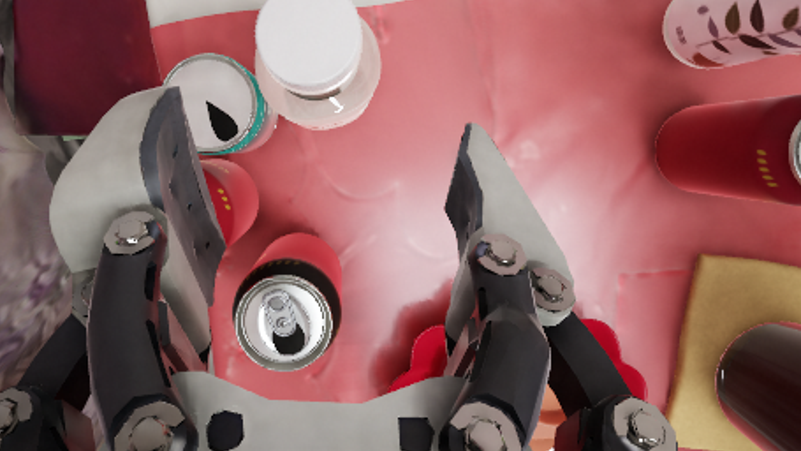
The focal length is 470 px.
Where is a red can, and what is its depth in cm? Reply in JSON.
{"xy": [736, 136], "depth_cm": 29.1}
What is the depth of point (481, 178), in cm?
10.4
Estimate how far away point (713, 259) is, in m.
0.37
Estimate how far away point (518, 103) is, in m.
0.37
